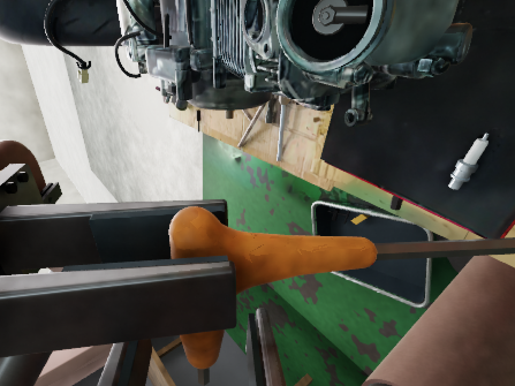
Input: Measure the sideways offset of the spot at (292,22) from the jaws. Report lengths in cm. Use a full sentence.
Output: The left/right gap between the gripper fingers and the spot at (292,22) measures 5.1 centimeters right.
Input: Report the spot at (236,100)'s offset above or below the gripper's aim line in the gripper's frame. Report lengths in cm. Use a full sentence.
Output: The up/down offset of the spot at (236,100) from the tool axis, in the tool frame, is 1.8 centimeters up.
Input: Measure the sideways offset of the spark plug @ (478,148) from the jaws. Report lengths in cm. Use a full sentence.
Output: The left/right gap between the gripper fingers and the spark plug @ (478,148) measures 25.9 centimeters right.
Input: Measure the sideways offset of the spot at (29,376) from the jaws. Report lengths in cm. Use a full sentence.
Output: The left/right gap between the gripper fingers and the spot at (29,376) measures 24.2 centimeters left.
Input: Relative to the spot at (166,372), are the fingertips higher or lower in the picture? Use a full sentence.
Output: The fingertips are higher in the picture.
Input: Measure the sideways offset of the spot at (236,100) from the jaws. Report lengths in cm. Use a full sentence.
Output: The left/right gap between the gripper fingers and the spot at (236,100) measures 3.0 centimeters right.
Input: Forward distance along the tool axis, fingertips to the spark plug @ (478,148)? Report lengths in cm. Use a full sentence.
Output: Projected onto the approach axis, the distance from the fingertips to the spark plug @ (478,148) comes to 20.6 centimeters.
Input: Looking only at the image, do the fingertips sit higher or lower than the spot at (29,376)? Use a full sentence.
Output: The fingertips are higher in the image.
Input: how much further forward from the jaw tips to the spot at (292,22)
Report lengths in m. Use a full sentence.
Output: Counting only the direction the gripper points, the spot at (292,22) is ahead of the jaw tips by 0.132 meters.
